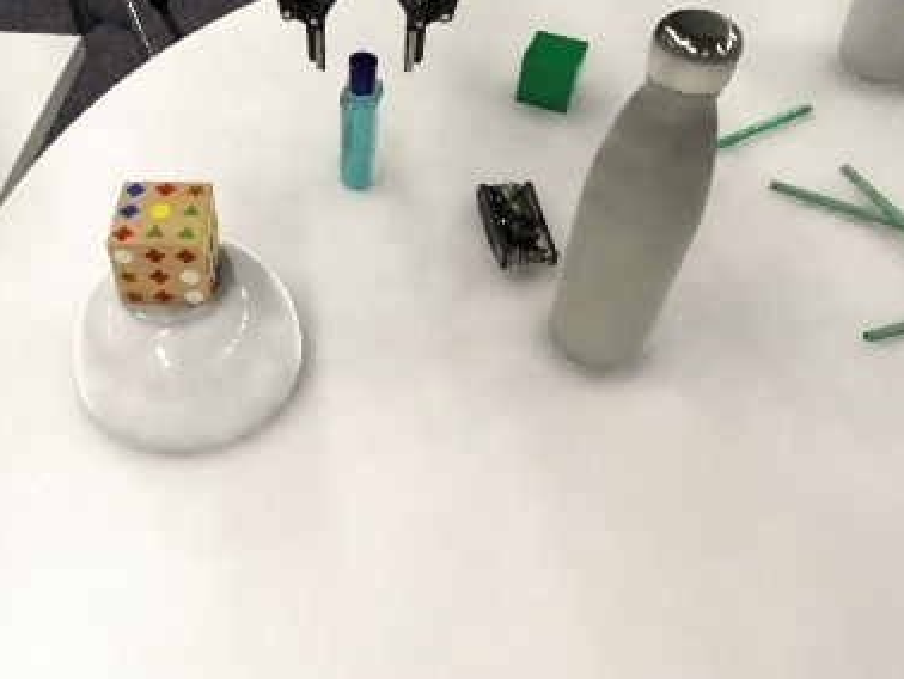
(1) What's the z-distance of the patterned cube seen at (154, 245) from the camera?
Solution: 474 mm
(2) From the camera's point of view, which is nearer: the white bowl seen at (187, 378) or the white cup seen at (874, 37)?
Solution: The white bowl
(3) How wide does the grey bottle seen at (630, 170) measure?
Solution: 69 mm
